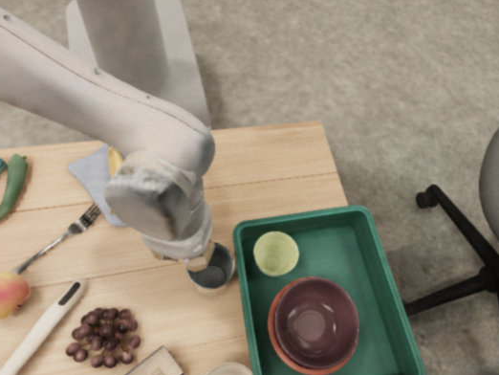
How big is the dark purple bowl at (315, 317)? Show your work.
Real size ≈ 14.7 cm
Opposite edges: (316, 277), (316, 369)
Size in pixels = 369 − 277 = 92 px
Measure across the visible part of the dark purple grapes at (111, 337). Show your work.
Real size ≈ 10.7 cm
Opposite edges: (72, 336), (140, 339)
Size in pixels = √((140 − 72)² + (339 − 336)²) = 68 px
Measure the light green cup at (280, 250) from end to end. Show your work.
Real size ≈ 8.4 cm
Opposite edges: (256, 261), (297, 244)
Size in pixels = √((297 − 256)² + (261 − 244)²) = 44 px
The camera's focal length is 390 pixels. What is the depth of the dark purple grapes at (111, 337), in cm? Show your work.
Depth = focal length × real size / size in pixels = 390 × 10.7 / 68 = 61.4 cm
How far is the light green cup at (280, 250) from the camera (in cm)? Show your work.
Depth = focal length × real size / size in pixels = 390 × 8.4 / 44 = 74.5 cm
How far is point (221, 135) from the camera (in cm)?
89.1
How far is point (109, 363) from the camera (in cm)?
63.3
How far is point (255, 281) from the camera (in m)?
0.746
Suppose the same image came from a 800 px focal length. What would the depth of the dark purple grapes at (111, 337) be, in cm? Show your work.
Depth = focal length × real size / size in pixels = 800 × 10.7 / 68 = 125.9 cm
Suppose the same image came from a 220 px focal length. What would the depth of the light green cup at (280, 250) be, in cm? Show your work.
Depth = focal length × real size / size in pixels = 220 × 8.4 / 44 = 42.0 cm
